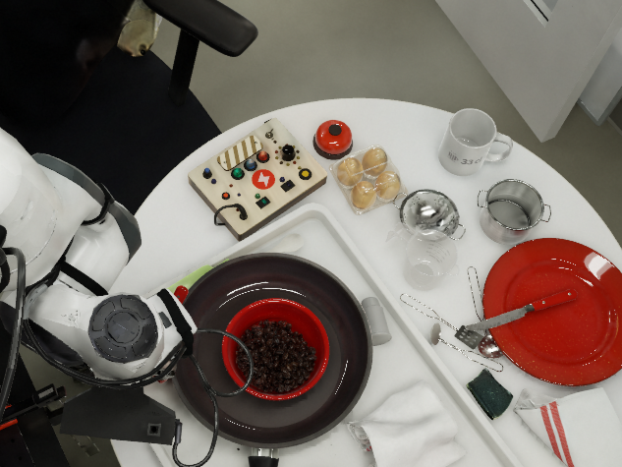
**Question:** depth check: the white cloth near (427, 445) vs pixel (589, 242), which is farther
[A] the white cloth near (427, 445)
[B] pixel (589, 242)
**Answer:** [B] pixel (589, 242)

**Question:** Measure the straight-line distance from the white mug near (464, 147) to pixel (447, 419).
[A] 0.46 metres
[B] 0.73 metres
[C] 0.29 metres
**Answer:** [A] 0.46 metres

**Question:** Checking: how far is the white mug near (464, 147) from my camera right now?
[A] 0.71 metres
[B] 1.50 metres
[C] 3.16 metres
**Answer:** [B] 1.50 metres

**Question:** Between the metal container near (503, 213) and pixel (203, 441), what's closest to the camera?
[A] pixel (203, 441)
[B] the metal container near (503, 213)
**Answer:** [A] pixel (203, 441)

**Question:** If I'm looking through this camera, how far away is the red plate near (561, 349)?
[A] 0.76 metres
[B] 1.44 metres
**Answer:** [B] 1.44 metres

